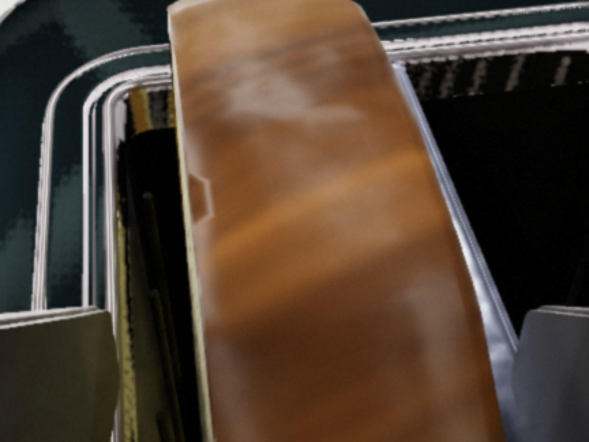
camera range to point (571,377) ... 8.6 cm
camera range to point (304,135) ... 8.8 cm
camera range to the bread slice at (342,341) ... 7.4 cm
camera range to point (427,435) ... 7.3 cm
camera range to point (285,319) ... 7.5 cm
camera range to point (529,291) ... 21.1 cm
